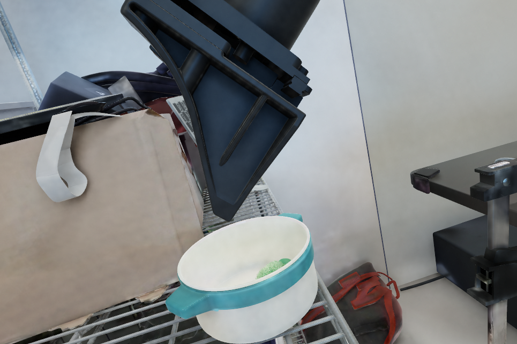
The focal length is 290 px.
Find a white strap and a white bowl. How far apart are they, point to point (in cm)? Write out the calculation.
White strap: at (60, 161), depth ≈ 34.0 cm
White bowl: at (233, 300), depth ≈ 21.3 cm
Gap in the image plane ≈ 25.0 cm
Depth gap = 34.0 − 21.3 = 12.7 cm
Distance = √(gap in the image plane² + depth gap²) = √(25.0² + 12.7²) = 28.0 cm
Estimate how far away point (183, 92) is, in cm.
14.8
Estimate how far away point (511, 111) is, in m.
1.15
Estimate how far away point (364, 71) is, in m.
1.01
